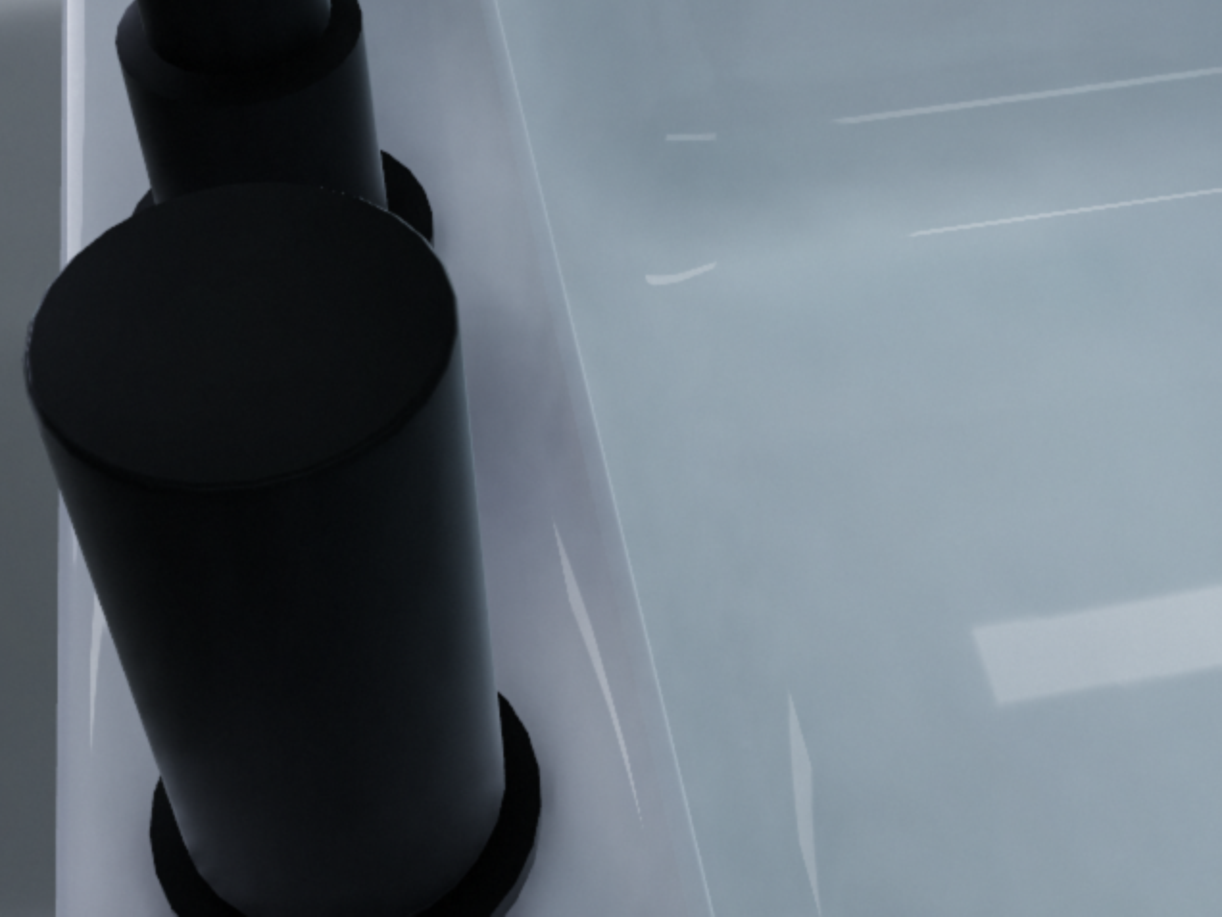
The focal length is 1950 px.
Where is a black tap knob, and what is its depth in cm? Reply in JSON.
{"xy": [235, 406], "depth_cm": 16.0}
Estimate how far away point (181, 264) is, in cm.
17.1
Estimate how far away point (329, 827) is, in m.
0.19
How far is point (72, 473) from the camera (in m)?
0.16
